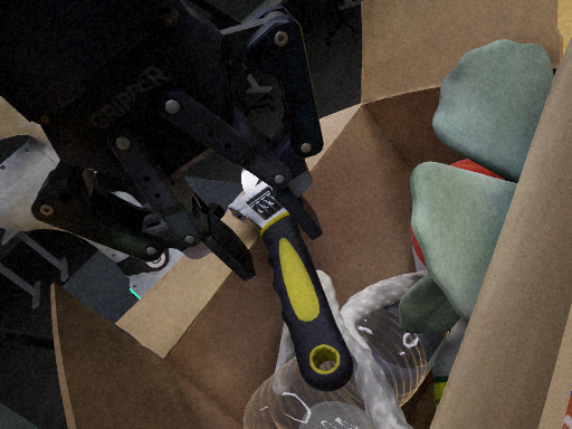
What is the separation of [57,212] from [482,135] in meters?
0.185

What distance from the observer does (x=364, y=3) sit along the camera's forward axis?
325mm

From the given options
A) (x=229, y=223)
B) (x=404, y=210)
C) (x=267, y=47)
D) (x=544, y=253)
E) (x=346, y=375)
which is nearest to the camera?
(x=544, y=253)

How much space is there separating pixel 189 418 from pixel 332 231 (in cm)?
16.7

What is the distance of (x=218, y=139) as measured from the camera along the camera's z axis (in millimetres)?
181

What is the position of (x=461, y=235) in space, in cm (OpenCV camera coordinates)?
(6.5, 0.8, 16.5)

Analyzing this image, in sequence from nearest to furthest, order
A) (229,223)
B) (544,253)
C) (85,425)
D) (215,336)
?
(544,253)
(85,425)
(215,336)
(229,223)

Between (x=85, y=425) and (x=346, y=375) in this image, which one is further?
(x=346, y=375)

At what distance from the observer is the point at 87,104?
0.171m

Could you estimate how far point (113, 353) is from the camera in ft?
0.618

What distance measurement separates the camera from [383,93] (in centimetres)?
32.5

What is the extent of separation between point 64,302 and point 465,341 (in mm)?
160

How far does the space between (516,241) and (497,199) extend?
5.8 cm

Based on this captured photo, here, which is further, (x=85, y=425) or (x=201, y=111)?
(x=201, y=111)

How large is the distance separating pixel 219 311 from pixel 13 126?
54.6 centimetres

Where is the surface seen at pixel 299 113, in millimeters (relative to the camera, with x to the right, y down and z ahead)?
(6, -42, 185)

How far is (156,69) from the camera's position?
0.550ft

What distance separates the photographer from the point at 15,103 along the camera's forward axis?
0.152 metres

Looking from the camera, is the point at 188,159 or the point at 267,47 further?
the point at 188,159

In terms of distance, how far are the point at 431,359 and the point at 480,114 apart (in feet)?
0.526

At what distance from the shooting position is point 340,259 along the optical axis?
0.327m

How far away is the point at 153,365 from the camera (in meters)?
0.218

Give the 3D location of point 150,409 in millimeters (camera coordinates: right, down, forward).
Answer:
(-51, 73, 169)
